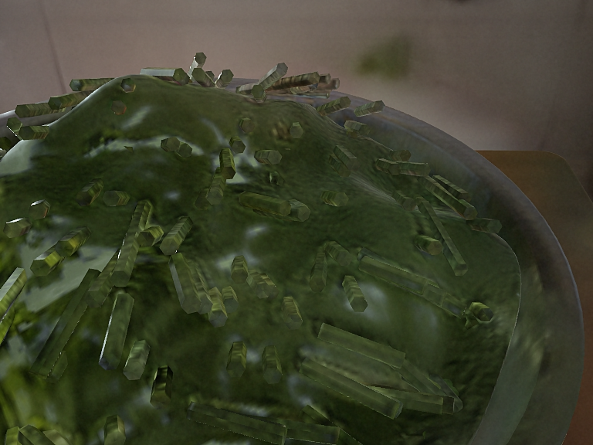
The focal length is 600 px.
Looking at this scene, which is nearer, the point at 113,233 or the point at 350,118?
the point at 113,233

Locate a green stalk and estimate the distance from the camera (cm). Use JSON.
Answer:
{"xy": [452, 259], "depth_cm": 16.6}

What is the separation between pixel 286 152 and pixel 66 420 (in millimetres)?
107

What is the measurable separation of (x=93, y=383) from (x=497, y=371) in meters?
0.100

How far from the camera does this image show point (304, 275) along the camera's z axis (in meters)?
0.169

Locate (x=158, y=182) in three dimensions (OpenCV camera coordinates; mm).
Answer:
(-41, -12, 176)

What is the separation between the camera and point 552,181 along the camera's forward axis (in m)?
0.365

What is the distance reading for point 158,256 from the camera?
15.5cm

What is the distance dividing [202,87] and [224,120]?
0.016 meters

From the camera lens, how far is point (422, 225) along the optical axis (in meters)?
0.181

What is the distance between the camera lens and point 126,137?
0.592ft

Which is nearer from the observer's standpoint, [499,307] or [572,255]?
[499,307]

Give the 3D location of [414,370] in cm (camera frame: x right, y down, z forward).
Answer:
(3.1, 3.9, 15.6)

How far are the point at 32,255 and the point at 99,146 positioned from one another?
42 mm

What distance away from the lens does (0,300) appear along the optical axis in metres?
0.132

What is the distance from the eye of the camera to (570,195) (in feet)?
1.157

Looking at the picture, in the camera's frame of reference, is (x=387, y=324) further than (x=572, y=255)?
No

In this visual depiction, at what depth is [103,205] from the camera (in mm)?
166
